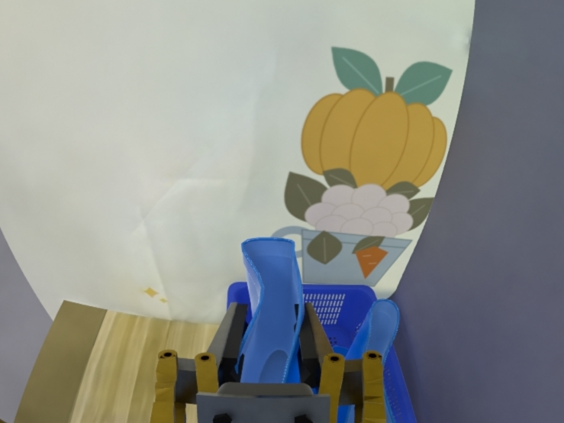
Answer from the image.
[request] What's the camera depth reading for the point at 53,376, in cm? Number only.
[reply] 34.8
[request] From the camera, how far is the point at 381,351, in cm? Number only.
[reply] 27.0
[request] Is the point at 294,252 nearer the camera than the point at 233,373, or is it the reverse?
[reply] point at 233,373
